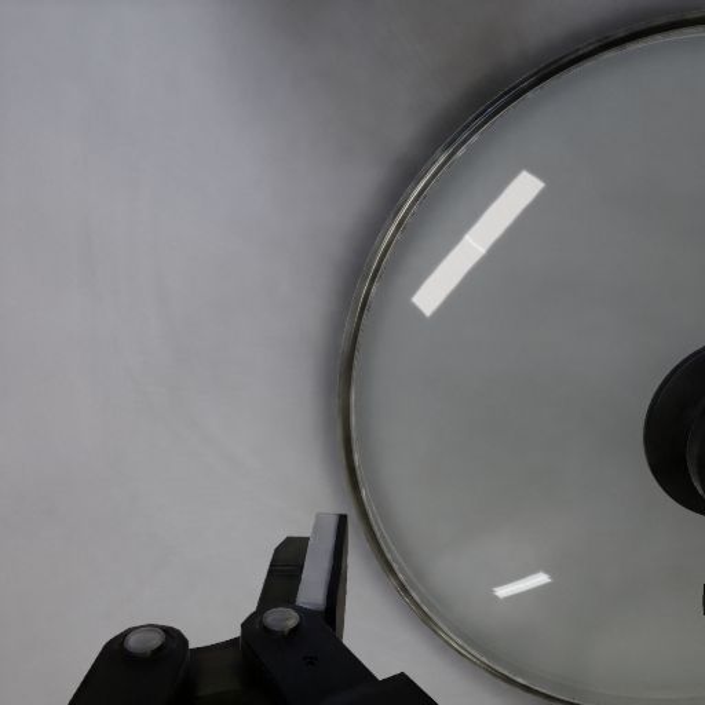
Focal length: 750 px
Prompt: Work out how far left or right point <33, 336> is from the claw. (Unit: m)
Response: 0.148m to the left

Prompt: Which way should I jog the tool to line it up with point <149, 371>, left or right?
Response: left

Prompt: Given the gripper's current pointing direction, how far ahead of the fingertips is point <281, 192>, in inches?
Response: 3.9in

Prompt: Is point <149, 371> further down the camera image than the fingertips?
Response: no

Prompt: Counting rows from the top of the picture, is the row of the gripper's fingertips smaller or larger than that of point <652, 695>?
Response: smaller

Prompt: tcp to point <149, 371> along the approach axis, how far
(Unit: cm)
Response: 9.8cm

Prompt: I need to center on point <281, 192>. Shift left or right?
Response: left

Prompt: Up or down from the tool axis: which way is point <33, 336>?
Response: up

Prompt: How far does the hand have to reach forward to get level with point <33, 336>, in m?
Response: 0.096m

